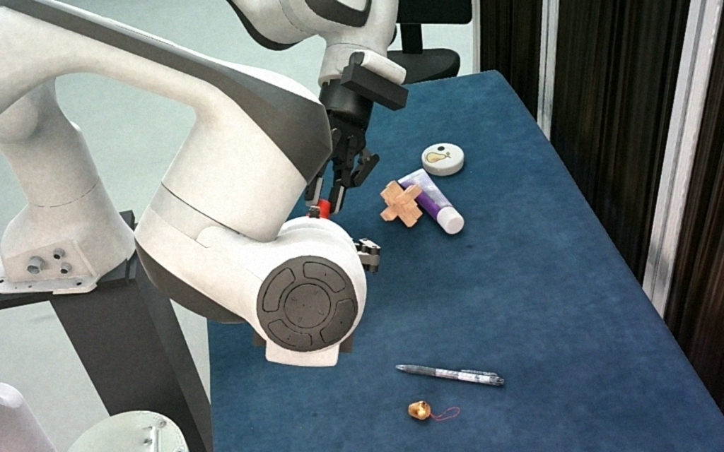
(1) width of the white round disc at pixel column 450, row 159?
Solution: 0.07 m.
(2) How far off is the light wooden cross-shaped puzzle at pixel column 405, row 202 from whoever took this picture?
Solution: 1.24 m.
